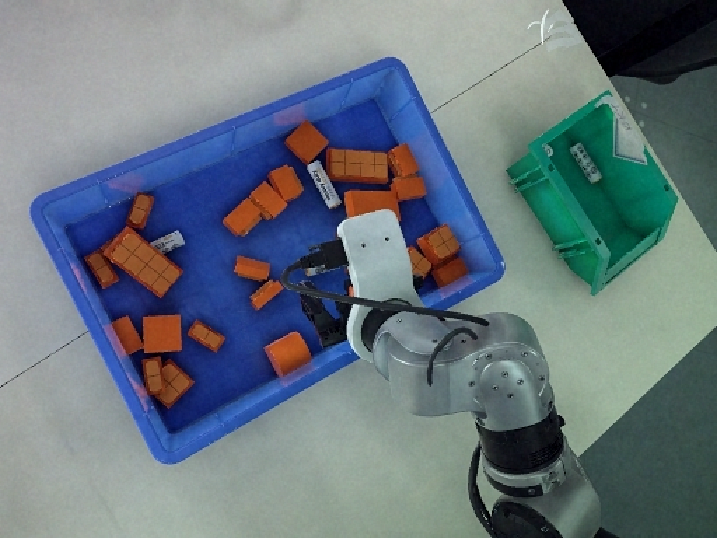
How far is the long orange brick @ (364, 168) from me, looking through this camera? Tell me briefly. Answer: Close to 65.6 cm.
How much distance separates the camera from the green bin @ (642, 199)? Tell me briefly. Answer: About 71.7 cm.
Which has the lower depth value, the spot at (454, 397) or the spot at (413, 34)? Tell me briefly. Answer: The nearer one is the spot at (454, 397).
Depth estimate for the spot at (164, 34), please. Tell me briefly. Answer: 63.5 cm.
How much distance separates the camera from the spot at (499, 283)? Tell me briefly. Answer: Looks like 70.2 cm.
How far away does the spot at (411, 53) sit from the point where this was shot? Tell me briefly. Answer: Depth: 71.1 cm.
